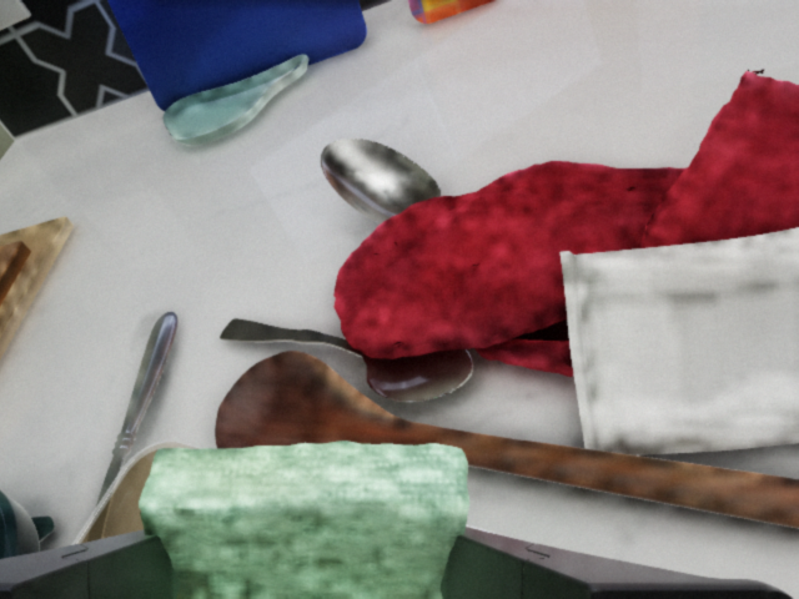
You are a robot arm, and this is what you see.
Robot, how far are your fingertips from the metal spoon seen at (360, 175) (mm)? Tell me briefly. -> Looks like 287 millimetres.
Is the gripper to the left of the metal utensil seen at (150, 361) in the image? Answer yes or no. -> No
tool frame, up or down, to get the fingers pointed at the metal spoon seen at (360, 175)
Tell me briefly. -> You'd move up.
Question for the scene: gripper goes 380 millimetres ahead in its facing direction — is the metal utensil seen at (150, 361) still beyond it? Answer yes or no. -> No
